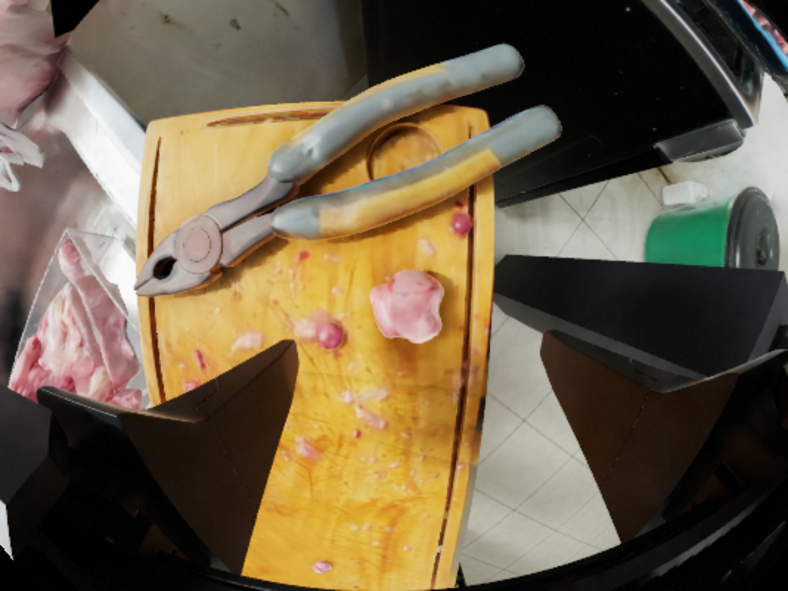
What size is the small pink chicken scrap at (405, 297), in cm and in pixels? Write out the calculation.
True size ≈ 2.7 cm
Edge pixels: (402, 337), (408, 269)
Size in pixels = √((408 - 402)² + (337 - 269)²) = 68 px
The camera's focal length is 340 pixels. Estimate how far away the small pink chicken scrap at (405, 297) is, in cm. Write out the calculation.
Distance = focal length × true size / size in pixels = 340 × 2.7 / 68 = 13.5 cm
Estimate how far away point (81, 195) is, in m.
0.262
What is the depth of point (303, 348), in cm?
14.5
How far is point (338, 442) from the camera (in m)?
0.146
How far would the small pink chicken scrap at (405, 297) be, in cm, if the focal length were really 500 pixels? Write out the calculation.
Distance = focal length × true size / size in pixels = 500 × 2.7 / 68 = 19.9 cm
